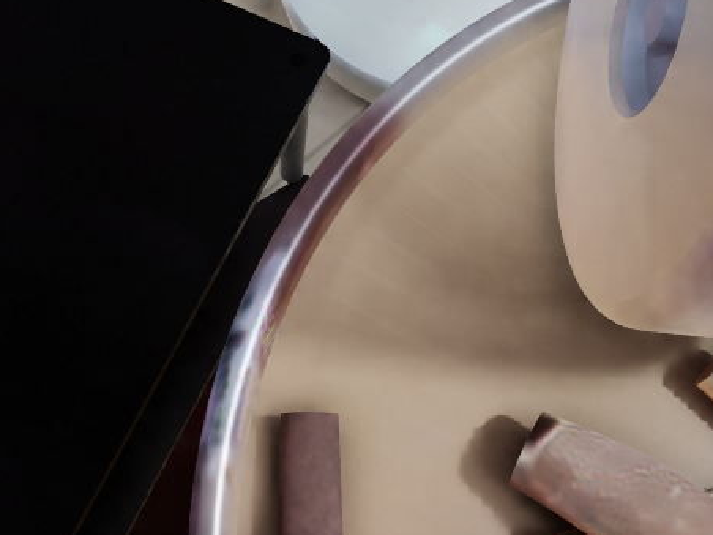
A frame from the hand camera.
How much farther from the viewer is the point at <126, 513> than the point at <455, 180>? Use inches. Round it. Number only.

14

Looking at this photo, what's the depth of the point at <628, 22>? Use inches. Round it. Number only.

9

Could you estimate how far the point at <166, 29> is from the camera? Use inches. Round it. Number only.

23

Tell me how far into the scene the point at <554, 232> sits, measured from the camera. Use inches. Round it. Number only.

11

